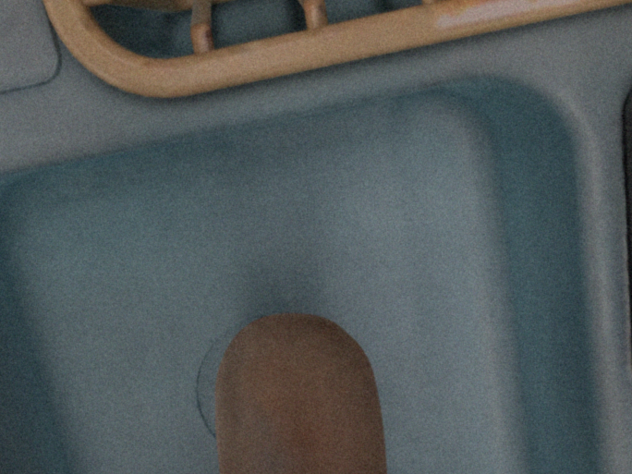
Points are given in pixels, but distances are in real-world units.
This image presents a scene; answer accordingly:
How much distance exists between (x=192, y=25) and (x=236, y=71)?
0.014 metres

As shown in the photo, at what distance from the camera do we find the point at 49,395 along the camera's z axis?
0.232 m

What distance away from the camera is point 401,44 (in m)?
0.162

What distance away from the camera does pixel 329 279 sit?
243mm

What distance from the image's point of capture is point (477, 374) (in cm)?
25.5

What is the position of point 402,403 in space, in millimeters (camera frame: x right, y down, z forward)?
(30, 59, 255)

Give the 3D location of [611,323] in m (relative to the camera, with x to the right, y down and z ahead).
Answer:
(0.074, 0.023, 0.189)

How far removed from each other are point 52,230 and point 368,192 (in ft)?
0.340

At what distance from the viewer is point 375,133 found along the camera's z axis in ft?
0.763

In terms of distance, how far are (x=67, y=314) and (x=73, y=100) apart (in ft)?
0.316

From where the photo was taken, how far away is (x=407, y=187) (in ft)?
0.780

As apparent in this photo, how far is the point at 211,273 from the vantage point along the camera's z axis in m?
0.238

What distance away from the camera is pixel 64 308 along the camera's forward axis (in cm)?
23.4

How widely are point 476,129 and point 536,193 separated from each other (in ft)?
0.113

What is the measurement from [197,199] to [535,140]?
0.102m

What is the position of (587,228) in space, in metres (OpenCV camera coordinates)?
(0.066, -0.001, 0.185)

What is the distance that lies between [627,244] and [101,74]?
0.131 meters

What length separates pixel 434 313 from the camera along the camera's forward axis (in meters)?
0.248
